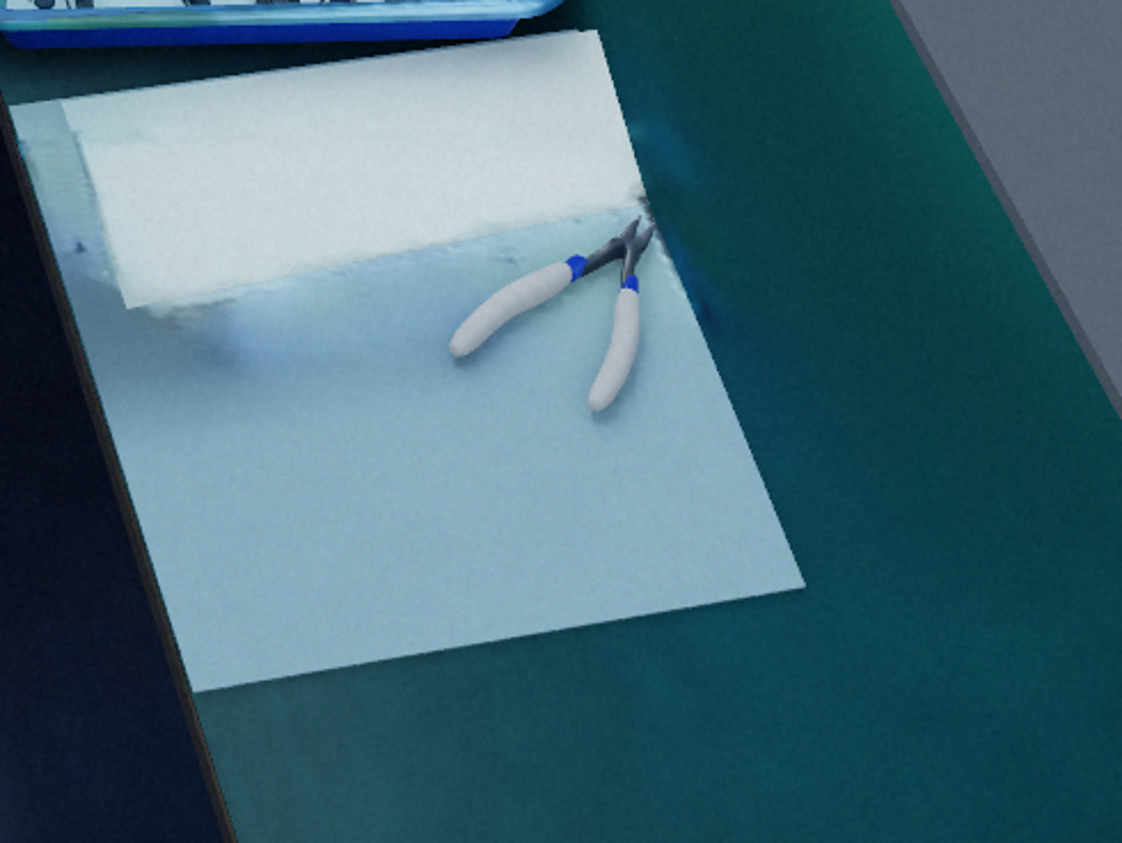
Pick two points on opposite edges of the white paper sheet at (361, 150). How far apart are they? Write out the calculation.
Physical size ≈ 28.5 cm
Endpoints: (94, 205), (618, 99)
Size in the image = √((618 − 94)² + (205 − 99)²) = 535 px
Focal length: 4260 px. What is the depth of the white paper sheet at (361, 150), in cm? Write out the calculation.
Distance = focal length × physical size ÷ size in the image = 4260 × 28.5 ÷ 535 = 226.9 cm
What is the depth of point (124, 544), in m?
2.987
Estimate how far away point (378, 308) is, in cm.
212.4
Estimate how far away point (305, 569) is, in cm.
199.6
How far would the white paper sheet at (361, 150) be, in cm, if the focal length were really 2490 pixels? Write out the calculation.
Distance = focal length × physical size ÷ size in the image = 2490 × 28.5 ÷ 535 = 132.6 cm
